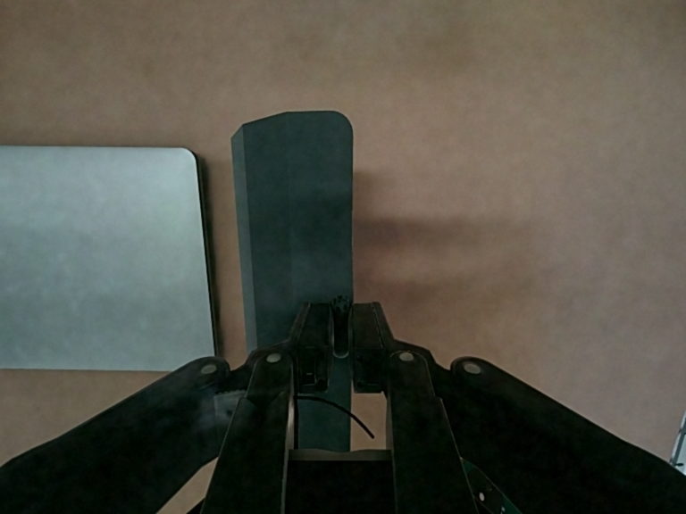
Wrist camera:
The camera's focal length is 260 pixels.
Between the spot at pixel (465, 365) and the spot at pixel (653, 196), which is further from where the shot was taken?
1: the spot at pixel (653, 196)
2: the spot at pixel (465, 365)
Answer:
1
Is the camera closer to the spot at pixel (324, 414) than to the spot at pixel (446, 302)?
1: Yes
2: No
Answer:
1
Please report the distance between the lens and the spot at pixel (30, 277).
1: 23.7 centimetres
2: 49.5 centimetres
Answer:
1
